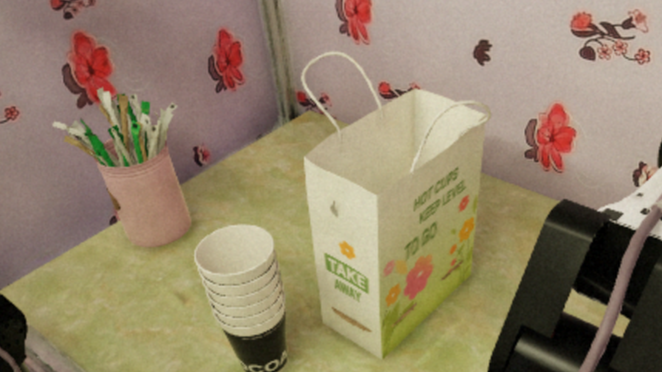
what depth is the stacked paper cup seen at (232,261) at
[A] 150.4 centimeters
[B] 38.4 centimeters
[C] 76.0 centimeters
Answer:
C
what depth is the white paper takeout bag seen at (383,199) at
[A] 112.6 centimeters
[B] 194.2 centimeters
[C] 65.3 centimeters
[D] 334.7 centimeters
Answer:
C
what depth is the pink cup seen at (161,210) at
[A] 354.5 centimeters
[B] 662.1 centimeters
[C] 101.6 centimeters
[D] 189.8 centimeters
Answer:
C
